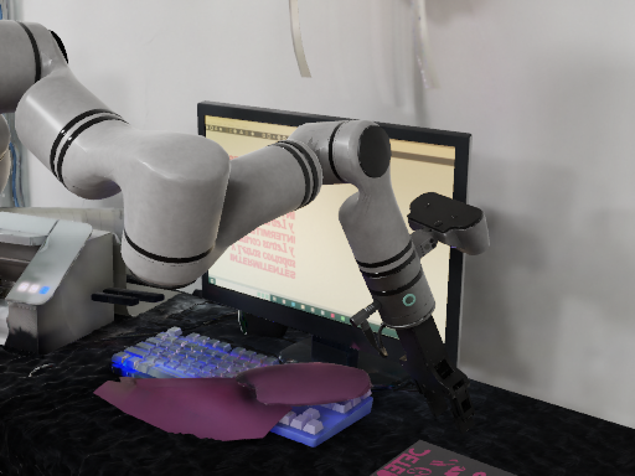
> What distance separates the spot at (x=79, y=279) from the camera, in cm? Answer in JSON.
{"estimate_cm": 136.1}
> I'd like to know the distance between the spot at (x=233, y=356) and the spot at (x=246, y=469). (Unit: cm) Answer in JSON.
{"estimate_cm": 26.0}
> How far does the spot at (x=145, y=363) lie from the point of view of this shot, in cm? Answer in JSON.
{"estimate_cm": 122.9}
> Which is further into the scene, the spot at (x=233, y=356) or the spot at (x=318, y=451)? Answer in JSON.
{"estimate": "spot at (x=233, y=356)"}
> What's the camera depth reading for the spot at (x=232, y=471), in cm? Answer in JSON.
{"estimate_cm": 100.6}
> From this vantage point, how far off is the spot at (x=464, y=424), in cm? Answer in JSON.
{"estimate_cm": 94.0}
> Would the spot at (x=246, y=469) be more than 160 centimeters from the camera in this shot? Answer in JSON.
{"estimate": false}
